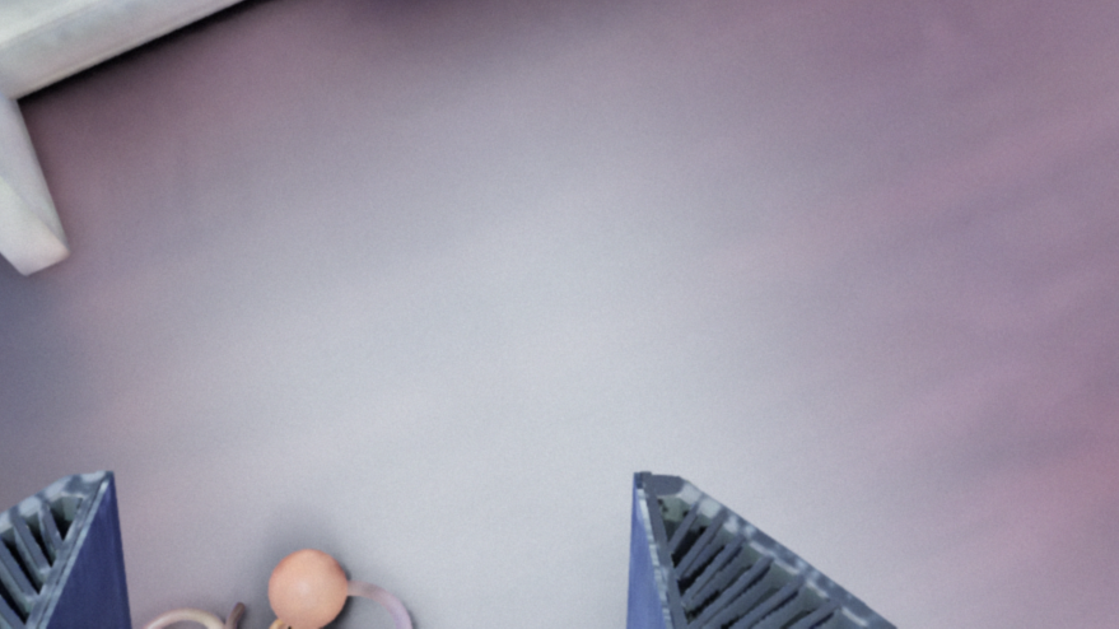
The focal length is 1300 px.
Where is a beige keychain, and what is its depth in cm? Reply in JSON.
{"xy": [315, 602], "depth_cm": 25.2}
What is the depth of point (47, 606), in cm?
11.4
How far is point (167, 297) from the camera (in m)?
0.285
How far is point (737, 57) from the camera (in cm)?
28.9
